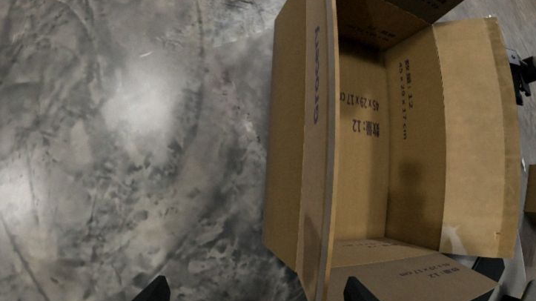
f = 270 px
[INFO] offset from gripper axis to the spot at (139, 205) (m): left: 0.209, down: 0.149
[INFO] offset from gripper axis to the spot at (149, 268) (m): left: 0.198, down: 0.250
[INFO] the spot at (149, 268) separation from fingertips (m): 0.386
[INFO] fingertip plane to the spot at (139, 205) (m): 0.271
